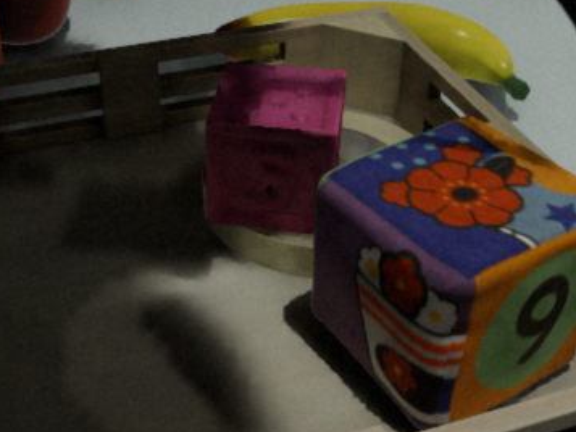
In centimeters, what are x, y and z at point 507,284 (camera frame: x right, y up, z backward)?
(7.1, -2.2, -31.9)

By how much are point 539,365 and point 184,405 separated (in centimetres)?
13.1

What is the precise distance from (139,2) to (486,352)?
15.83 inches

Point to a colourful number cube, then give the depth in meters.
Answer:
[404,226], 0.326 meters

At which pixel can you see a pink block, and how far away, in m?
(288, 139), 0.388 m

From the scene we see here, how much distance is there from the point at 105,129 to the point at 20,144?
0.143 feet

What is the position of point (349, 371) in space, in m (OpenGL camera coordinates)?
(0.023, -0.060, -0.379)

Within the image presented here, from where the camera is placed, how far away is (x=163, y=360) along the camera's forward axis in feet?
1.245

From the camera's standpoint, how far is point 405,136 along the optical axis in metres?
0.480

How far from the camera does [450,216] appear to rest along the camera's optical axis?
33.1 centimetres

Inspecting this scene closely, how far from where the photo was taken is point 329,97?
409 millimetres

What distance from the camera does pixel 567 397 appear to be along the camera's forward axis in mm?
309

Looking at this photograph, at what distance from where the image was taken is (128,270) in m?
0.421

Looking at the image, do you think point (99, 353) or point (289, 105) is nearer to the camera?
point (99, 353)

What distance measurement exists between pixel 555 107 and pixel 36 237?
298 mm

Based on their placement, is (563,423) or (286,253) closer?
(563,423)

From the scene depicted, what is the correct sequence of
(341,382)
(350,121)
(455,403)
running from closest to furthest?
(455,403)
(341,382)
(350,121)

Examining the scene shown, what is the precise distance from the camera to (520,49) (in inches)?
23.97

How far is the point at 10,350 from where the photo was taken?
380 millimetres
